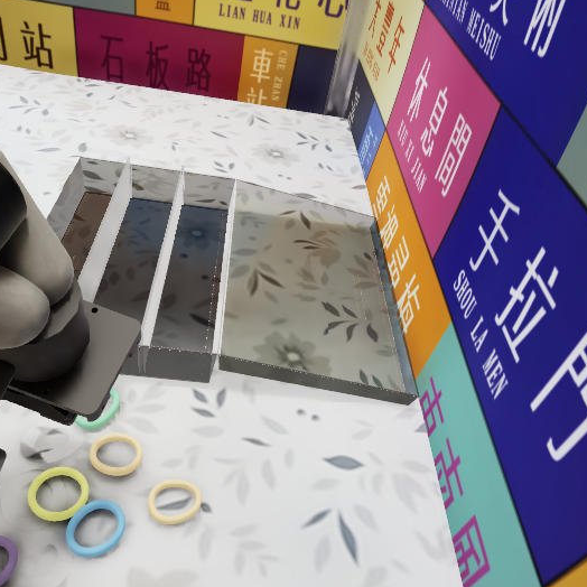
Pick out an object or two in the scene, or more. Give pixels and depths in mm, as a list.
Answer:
- purple ring (8, 571): 357 mm
- grey transparent storage box (292, 270): 632 mm
- grey divider (90, 283): 534 mm
- light orange hair tie (98, 463): 424 mm
- blue ring (74, 549): 376 mm

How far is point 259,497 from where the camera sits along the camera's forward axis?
43.7 cm

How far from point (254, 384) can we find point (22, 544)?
22.7 cm

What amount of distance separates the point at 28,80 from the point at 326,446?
2.666 ft

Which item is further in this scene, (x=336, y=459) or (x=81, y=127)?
(x=81, y=127)

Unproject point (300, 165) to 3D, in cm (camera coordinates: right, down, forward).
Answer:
(1.0, -20.0, 85.6)

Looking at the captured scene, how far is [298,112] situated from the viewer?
3.287 ft

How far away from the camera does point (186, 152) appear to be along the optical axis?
821 millimetres

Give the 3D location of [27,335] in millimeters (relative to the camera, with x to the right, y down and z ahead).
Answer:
(-129, 20, 260)

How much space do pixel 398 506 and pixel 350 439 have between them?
0.069 metres

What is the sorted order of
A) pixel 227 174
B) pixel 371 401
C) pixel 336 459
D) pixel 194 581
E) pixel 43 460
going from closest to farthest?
1. pixel 194 581
2. pixel 43 460
3. pixel 336 459
4. pixel 371 401
5. pixel 227 174

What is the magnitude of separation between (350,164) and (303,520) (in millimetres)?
604

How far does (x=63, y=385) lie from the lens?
1.001 ft

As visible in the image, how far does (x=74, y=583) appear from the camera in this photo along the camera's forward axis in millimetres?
367

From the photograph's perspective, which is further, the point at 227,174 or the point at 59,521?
the point at 227,174

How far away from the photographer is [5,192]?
23.5 centimetres

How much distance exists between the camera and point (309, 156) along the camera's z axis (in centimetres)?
88.4

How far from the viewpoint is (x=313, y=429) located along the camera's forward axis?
0.494m
